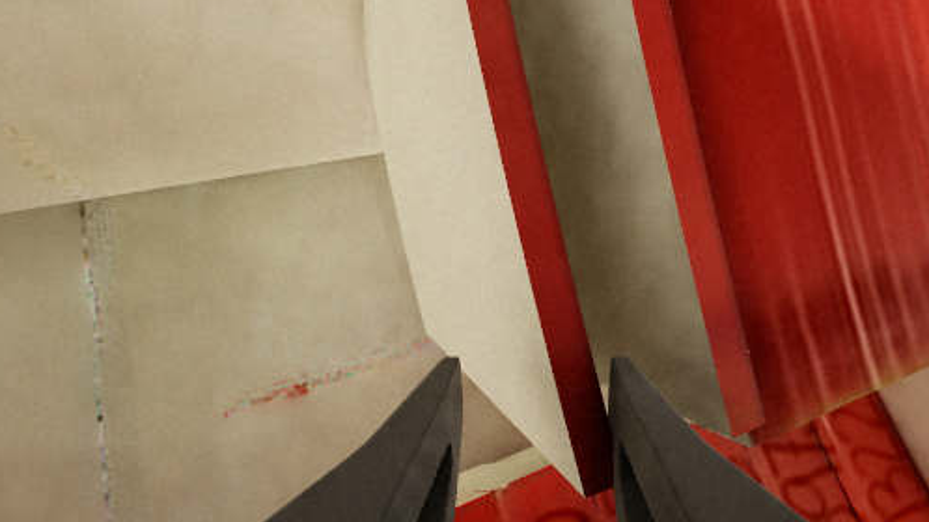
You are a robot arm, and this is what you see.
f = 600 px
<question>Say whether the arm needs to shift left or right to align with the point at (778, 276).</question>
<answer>right</answer>
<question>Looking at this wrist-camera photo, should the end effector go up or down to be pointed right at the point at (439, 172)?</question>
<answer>up</answer>
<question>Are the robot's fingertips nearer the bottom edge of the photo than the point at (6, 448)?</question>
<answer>no</answer>
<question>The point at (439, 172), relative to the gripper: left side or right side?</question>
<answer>left</answer>
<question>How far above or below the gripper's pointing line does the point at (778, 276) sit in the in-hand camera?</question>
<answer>up: 0.013 metres</answer>
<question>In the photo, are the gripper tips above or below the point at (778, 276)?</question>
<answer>below</answer>
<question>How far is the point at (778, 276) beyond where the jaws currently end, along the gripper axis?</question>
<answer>approximately 0.015 metres</answer>
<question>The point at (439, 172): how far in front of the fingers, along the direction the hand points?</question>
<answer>approximately 0.066 metres</answer>
